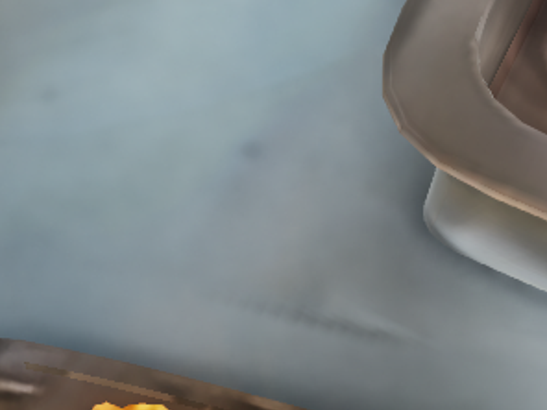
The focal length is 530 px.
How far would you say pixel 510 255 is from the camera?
0.18 meters

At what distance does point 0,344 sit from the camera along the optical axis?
0.505ft

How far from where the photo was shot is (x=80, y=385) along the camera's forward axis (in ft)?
0.51

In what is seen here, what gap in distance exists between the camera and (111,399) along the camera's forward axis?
0.16 m

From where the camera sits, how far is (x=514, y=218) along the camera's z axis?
0.524 feet

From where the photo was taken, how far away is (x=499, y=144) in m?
0.12
